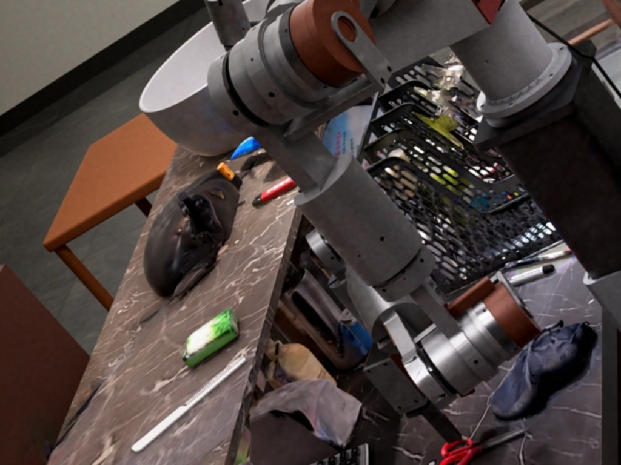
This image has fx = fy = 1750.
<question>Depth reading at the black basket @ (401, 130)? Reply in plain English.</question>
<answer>Maybe 271 cm.</answer>
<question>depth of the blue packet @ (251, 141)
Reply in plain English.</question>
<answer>Roughly 276 cm.</answer>
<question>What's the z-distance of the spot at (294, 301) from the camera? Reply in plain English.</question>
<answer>The depth is 273 cm.</answer>
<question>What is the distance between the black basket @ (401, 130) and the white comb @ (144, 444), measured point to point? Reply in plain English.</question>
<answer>Best guess: 74 cm.</answer>
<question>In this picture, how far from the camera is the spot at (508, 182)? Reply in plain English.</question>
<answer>I'd estimate 272 cm.</answer>
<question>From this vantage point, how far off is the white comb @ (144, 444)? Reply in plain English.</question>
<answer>222 cm.</answer>
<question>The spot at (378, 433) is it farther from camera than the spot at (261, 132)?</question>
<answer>Yes.</answer>
